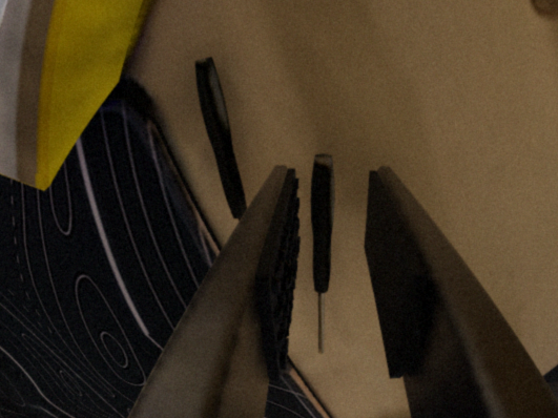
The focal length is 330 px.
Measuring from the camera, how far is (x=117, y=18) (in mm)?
65

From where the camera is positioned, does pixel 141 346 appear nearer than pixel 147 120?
No

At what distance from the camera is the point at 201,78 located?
0.082 meters

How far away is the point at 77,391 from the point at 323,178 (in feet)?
0.567

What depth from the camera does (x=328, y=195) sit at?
0.307ft

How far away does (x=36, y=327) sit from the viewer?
12.3 centimetres

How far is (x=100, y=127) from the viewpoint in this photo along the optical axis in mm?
89

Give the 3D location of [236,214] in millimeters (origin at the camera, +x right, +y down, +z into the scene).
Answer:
(-13, 2, 98)

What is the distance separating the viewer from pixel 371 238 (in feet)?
0.267

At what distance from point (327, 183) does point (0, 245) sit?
0.136 m

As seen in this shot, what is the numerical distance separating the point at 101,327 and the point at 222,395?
0.119m

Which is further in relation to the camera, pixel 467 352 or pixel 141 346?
pixel 141 346

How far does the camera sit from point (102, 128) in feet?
0.292

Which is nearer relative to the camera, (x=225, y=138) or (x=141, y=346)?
(x=225, y=138)

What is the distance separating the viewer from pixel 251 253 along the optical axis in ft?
0.159

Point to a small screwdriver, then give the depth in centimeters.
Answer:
(326,192), 9.3 centimeters

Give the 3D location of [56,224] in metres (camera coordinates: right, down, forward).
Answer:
(-0.081, 0.005, 0.101)

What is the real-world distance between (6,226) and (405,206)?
0.142 metres
